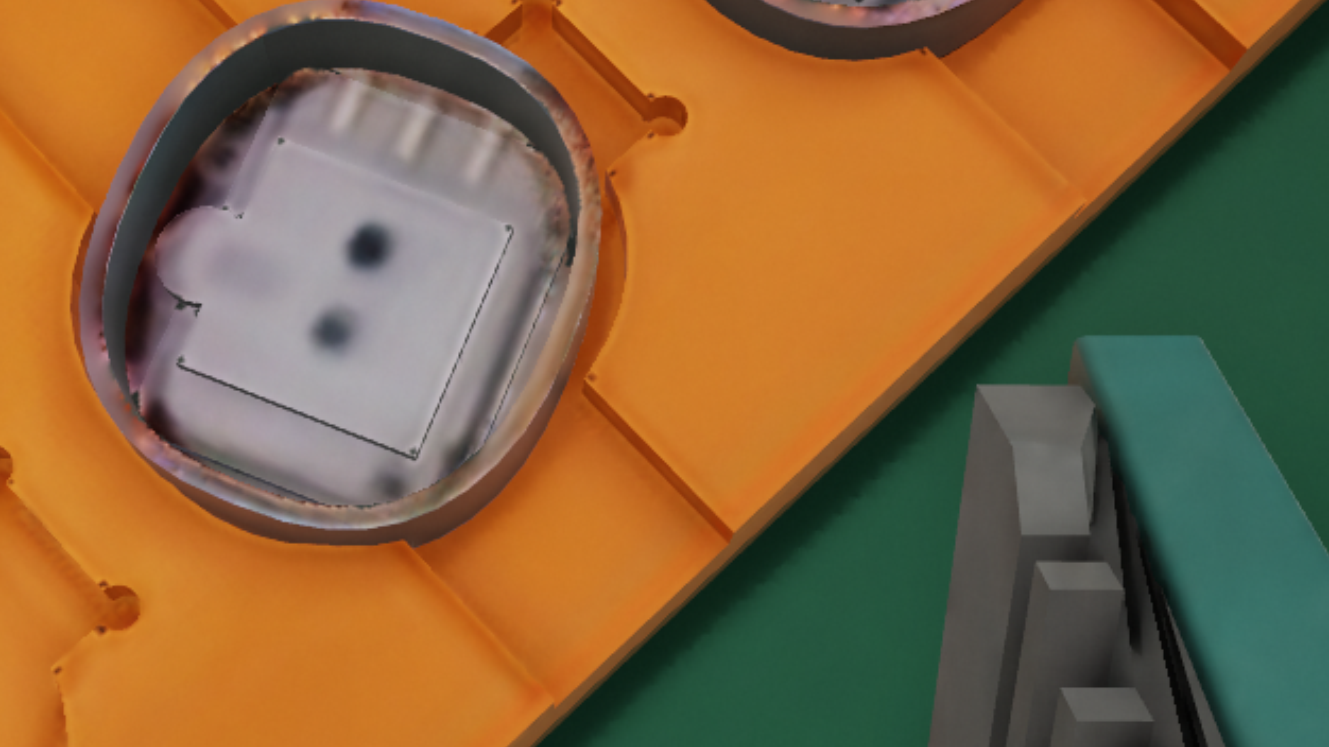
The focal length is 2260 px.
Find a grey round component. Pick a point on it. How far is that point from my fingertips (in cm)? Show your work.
Where the fingertips would meet: at (420, 641), depth ≈ 7.9 cm
Grey round component: at (317, 313), depth ≈ 12.3 cm
Ahead = object depth − fingertip depth = 12.3 − 7.9 = 4.4 cm
Right of the fingertips ≈ -0.7 cm
Down from the fingertips ≈ -1.4 cm
Total distance = √(ahead² + right² + down²) = √(4.4² + (-0.7)² + (-1.4)²) = 4.7 cm
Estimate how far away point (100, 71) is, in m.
0.129
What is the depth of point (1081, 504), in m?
0.066
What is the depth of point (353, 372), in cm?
12.2
